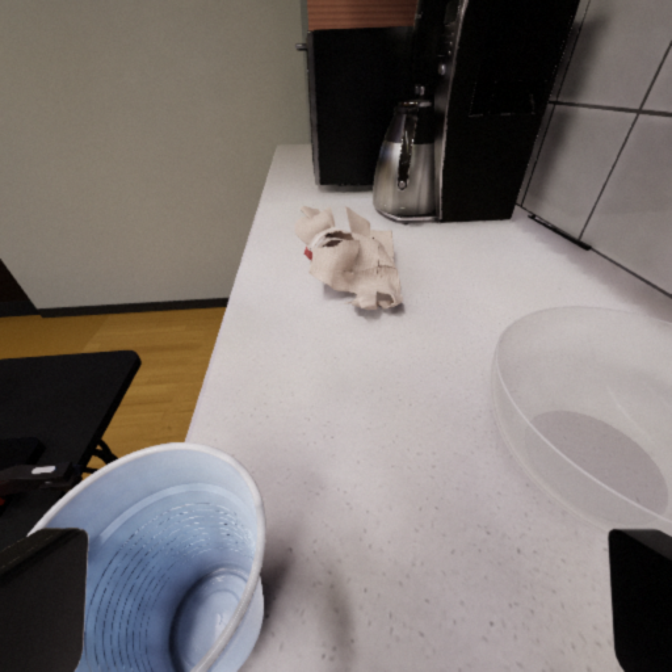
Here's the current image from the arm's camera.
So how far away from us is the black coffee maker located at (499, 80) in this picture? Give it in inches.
21.3
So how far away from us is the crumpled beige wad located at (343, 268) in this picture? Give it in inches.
17.5
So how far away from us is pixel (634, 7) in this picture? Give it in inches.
18.8
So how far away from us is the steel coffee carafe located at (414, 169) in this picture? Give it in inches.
25.6
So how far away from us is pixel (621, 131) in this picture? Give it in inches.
20.1
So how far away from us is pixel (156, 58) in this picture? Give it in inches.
50.4
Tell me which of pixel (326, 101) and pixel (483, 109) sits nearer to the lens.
pixel (483, 109)
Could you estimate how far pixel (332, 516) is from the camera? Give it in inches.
9.5
